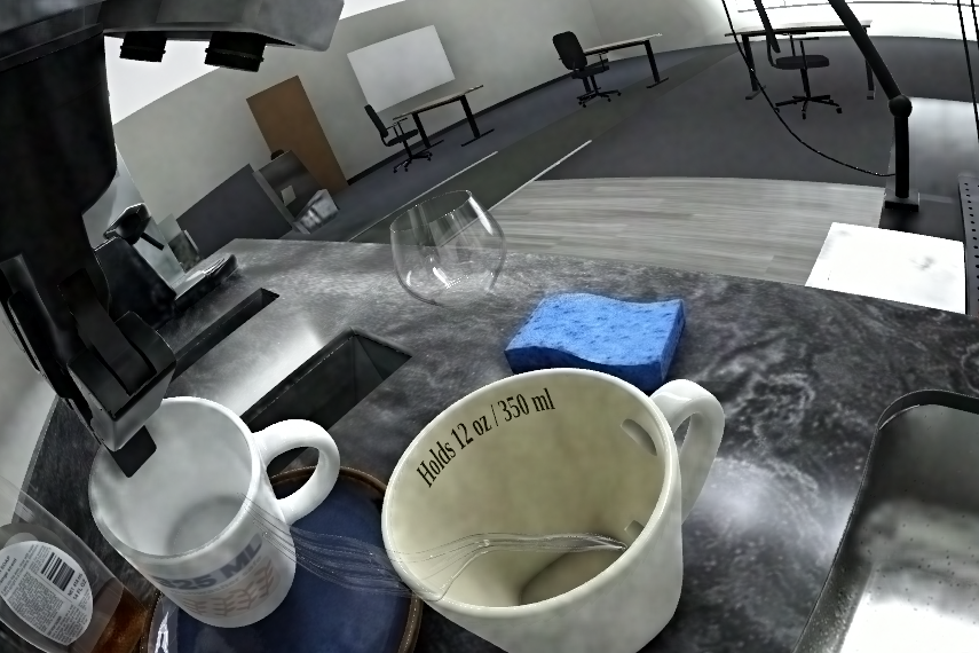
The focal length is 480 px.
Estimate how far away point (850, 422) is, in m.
0.220
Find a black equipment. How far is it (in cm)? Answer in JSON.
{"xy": [121, 265], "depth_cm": 86.7}
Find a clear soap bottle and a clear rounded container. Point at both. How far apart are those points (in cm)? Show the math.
Clear soap bottle: at (44, 557), depth ≈ 18.2 cm
Clear rounded container: at (465, 257), depth ≈ 43.0 cm
Offset across the image ≈ 34.6 cm
Depth offset = 43.0 − 18.2 = 24.8 cm
Straight-line distance = √(offset across the image² + depth offset²) = √(34.6² + 24.8²) = 42.6 cm
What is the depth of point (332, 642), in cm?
20.5
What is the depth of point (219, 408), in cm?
18.1
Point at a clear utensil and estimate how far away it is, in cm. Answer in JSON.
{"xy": [349, 567], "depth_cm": 9.7}
